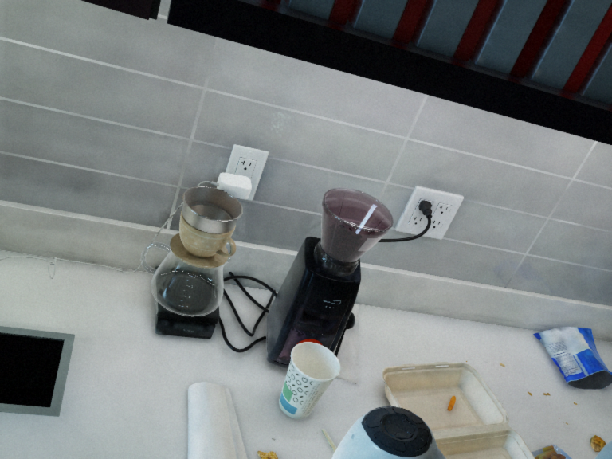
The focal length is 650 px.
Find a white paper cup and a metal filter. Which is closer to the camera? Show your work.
White paper cup: pixel (300, 385), depth ~ 108.8 cm
Metal filter: pixel (213, 212), depth ~ 121.2 cm
Comparison: 108.8 < 121.2
Closer: white paper cup
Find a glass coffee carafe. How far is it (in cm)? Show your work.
Location: (187, 297)
Endpoints: (152, 274), (222, 290)
Span in the image = sqrt((222 - 152)**2 + (290 - 274)**2) = 72 px
Actual span ~ 13.7 cm
Depth = focal length * actual span / span in the image = 650 * 13.7 / 72 = 123.7 cm
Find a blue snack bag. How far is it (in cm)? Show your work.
Location: (587, 361)
Endpoints: (559, 327), (601, 388)
Span in the image = sqrt((601 - 559)**2 + (388 - 327)**2) = 74 px
Actual span ~ 16.9 cm
Depth = focal length * actual span / span in the image = 650 * 16.9 / 74 = 148.4 cm
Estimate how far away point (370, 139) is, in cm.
126.0
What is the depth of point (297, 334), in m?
1.178
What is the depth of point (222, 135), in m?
1.202
